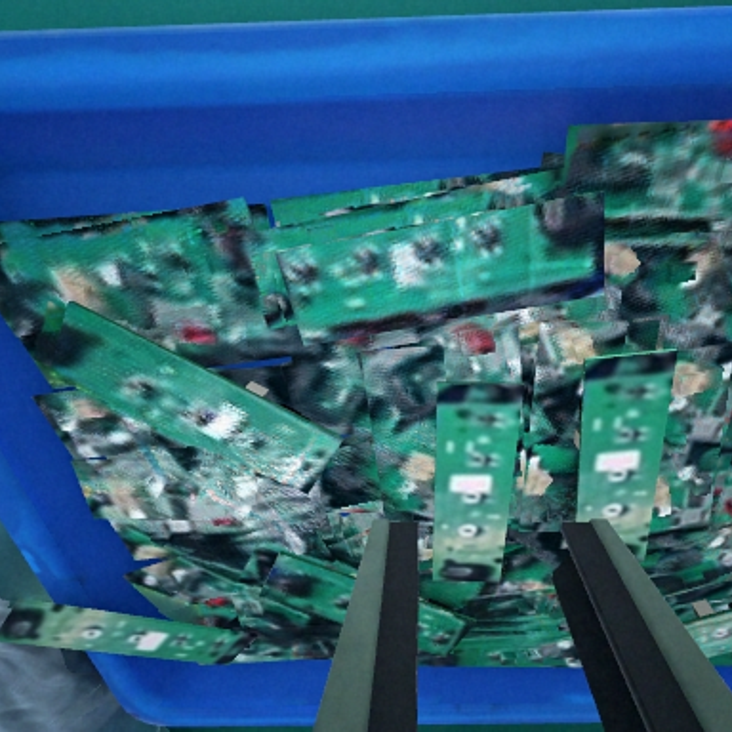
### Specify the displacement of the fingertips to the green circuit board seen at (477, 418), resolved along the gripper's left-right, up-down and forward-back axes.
The fingertips need to go 0.1 cm left, 2.7 cm up and 2.5 cm forward.

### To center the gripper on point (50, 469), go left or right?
I'm going with left.

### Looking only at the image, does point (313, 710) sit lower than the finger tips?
Yes.

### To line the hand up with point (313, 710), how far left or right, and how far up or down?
6.7 cm left and 12.3 cm down in the gripper's own frame.

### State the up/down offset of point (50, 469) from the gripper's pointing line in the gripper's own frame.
Go 0.3 cm up.

